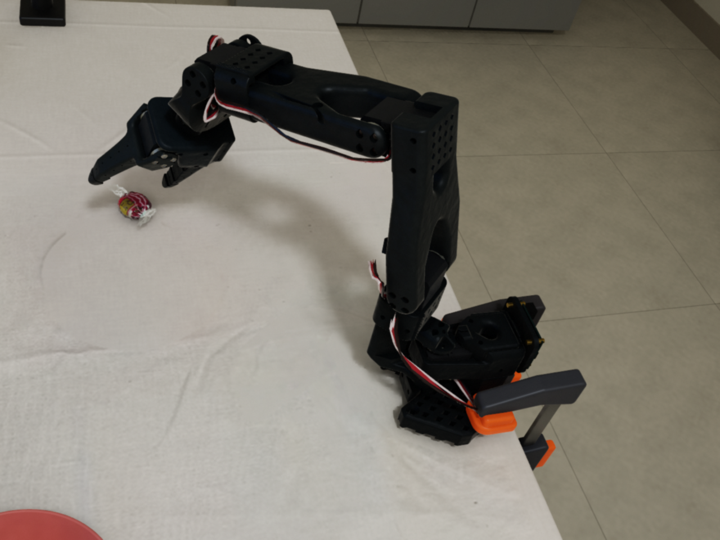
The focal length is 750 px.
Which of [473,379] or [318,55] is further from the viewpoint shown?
[318,55]

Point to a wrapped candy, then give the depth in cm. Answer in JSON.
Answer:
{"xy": [130, 204], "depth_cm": 68.8}

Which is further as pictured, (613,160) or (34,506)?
(613,160)

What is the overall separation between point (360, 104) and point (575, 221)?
1.63m

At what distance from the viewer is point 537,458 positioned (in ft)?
2.16

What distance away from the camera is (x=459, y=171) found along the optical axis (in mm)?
2080

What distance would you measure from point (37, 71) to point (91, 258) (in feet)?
0.95

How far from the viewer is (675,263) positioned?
1.98 metres

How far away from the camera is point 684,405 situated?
1650mm

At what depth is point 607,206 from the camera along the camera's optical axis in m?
2.09

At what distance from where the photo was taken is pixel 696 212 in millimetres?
2148

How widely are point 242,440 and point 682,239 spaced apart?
1.79 m

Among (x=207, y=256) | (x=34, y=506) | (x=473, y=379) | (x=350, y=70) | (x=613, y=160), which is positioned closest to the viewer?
(x=34, y=506)

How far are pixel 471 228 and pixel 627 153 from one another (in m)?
0.69

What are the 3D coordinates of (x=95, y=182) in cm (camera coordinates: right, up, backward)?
(-21.6, 7.1, -61.1)

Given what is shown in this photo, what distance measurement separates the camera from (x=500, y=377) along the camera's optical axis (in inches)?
23.25

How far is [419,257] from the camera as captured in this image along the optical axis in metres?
0.49

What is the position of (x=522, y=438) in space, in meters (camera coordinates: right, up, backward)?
(0.140, -0.145, -0.642)
